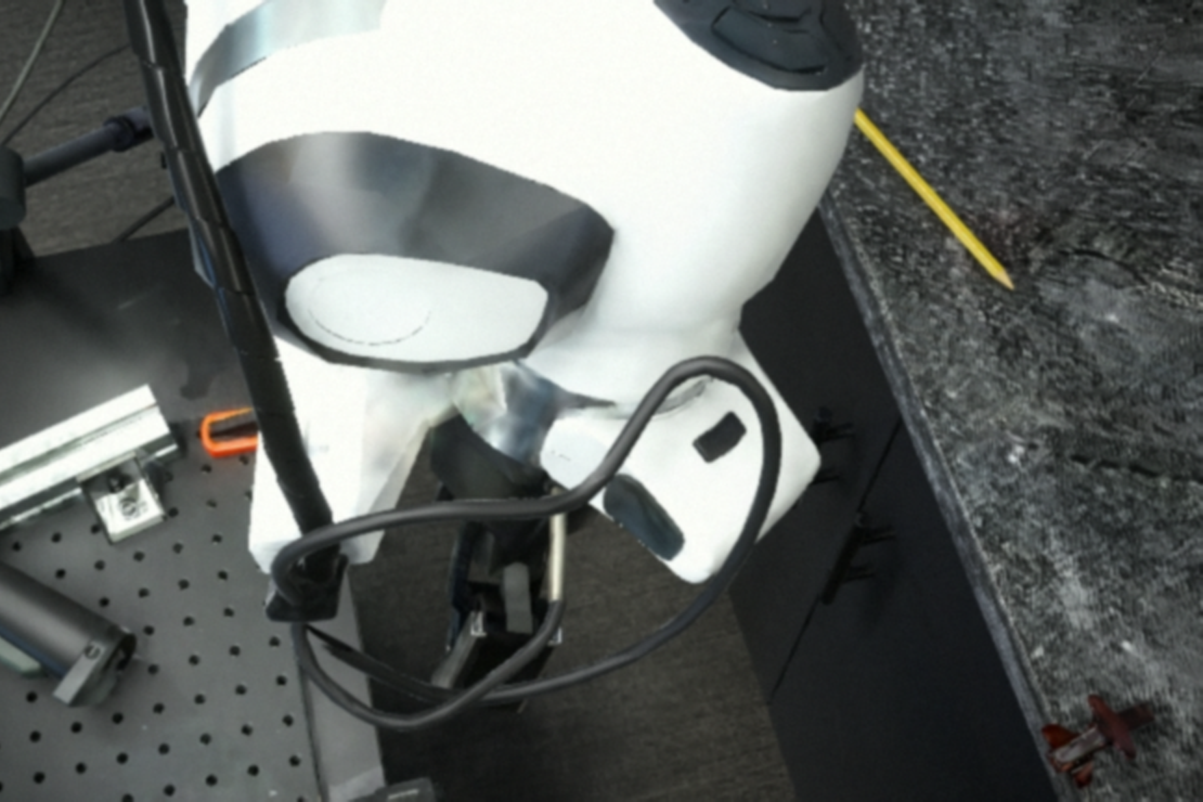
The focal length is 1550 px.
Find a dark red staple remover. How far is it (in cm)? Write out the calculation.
Location: (1118, 724)
Opposite edges: (1052, 766), (1145, 704)
Apparent span = sqrt((1145 - 1052)**2 + (766 - 704)**2) = 112 px
Real span ~ 5.9 cm
Depth = focal length * real span / apparent span = 1550 * 5.9 / 112 = 81.7 cm
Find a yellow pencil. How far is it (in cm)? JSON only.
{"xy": [871, 132], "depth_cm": 100.1}
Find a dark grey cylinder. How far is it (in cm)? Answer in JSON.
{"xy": [8, 633], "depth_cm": 93.5}
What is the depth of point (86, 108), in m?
2.121
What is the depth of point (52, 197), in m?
2.058
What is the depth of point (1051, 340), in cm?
93.8
